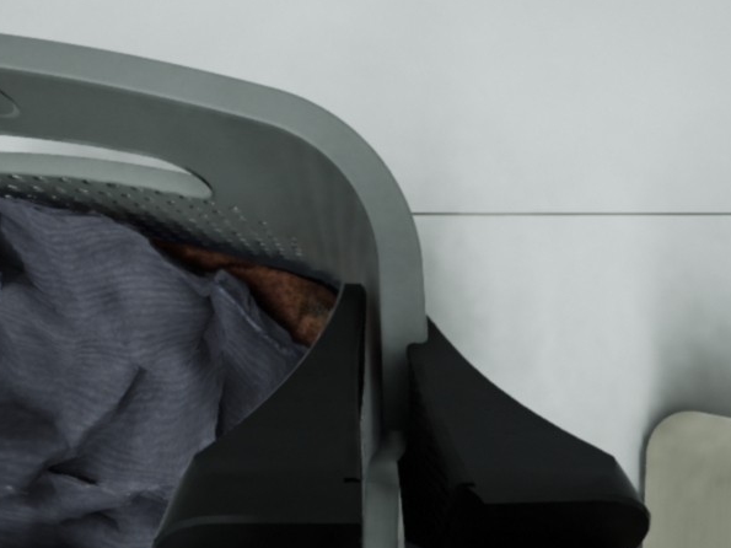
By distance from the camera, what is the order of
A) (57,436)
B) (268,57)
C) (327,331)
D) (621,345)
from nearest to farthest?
(327,331) < (57,436) < (621,345) < (268,57)

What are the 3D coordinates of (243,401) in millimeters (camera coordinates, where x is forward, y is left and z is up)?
(178, 55, -58)

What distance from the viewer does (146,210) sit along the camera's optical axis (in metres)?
0.188

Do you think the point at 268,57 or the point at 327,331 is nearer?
the point at 327,331

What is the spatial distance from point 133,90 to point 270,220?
3.02 inches

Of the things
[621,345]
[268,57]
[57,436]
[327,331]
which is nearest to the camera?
[327,331]

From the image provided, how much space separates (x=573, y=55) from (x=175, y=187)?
0.320m

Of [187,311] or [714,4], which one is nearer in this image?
[187,311]

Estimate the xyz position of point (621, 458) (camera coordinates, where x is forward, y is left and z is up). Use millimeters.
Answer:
(264, -167, -121)

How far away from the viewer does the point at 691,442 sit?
0.231 metres

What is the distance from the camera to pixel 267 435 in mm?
52

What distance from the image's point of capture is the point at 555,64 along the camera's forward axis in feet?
1.030

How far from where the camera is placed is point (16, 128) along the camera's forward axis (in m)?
0.123

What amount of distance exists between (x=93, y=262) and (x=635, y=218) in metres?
0.343

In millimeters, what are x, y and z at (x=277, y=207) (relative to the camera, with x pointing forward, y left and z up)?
(145, 33, 25)

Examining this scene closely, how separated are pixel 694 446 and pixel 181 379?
277 mm

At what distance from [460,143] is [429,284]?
11.1cm

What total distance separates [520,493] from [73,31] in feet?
1.402

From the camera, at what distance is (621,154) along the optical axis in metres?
0.302

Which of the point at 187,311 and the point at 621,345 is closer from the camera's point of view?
the point at 187,311

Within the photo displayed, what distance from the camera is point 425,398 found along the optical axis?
0.063 metres

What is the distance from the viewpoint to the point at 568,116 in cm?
30.6

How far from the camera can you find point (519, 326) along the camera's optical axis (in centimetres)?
27.7
